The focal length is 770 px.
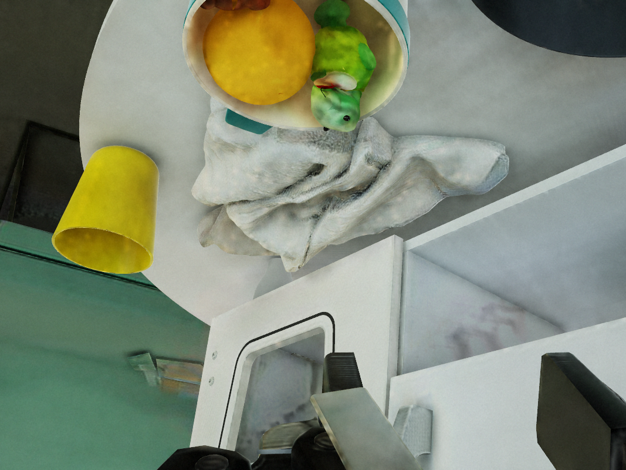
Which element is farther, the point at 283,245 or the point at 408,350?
the point at 283,245

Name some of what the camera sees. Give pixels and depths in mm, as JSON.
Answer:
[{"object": "orange toy food", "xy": [268, 39], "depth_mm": 419}, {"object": "white cloth", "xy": [291, 170], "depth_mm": 538}, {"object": "green plush toy", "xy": [339, 53], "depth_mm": 443}, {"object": "yellow container", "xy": [97, 240], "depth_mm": 633}]

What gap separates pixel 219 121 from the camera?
1.761ft

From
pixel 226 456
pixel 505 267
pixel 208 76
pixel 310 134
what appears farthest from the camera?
pixel 505 267

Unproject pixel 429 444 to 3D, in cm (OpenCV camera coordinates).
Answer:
(6.9, 12.4, 45.7)

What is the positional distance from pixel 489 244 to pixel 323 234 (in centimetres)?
12.3

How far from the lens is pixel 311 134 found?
0.54m

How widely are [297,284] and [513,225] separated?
201 millimetres

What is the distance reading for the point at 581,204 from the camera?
0.49 m

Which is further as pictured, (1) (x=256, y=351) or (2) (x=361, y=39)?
(1) (x=256, y=351)

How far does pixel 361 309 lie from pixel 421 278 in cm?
5.0

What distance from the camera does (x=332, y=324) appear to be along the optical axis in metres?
0.58

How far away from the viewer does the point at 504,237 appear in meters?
0.54

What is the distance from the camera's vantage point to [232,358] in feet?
2.25

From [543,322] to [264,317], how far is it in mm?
236

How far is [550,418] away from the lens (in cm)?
16.2

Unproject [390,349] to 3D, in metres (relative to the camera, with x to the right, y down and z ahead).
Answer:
(0.053, 0.078, 0.524)

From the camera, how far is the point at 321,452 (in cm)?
11.8
